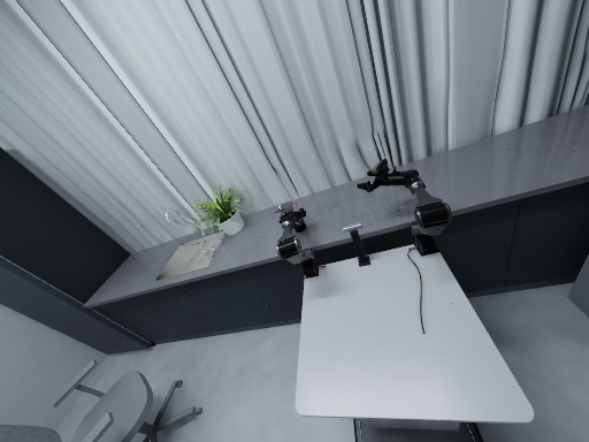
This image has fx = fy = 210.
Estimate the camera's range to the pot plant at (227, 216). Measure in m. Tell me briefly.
Maybe 1.69 m.
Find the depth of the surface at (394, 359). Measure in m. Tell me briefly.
Roughly 0.76 m from the viewpoint.
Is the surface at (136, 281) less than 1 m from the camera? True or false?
false
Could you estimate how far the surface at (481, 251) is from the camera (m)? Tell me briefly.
I'd say 1.19 m.
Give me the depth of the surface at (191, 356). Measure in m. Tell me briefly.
Looks like 2.05 m.
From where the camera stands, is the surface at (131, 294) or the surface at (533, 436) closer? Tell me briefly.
The surface at (533, 436), by the look of it.
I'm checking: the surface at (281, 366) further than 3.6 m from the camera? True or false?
false
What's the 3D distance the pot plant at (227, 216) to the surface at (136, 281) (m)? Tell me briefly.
Looks like 0.99 m.
